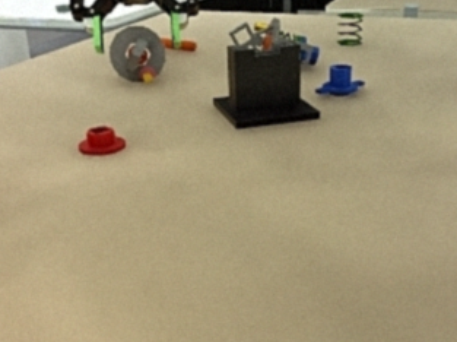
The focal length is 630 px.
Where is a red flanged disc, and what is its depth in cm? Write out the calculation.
Pixel: (94, 146)
Edge pixels: (83, 141), (125, 141)
Size in pixels = 125 − 83 = 42 px
Real size ≈ 3.7 cm
Distance = focal length × real size ÷ size in pixels = 630 × 3.7 ÷ 42 = 55.5 cm
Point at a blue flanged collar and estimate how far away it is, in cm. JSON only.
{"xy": [338, 84], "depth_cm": 67.4}
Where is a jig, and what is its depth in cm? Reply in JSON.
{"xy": [270, 101], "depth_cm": 61.6}
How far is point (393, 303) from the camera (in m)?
0.330
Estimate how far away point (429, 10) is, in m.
1.867
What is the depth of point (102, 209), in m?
0.438
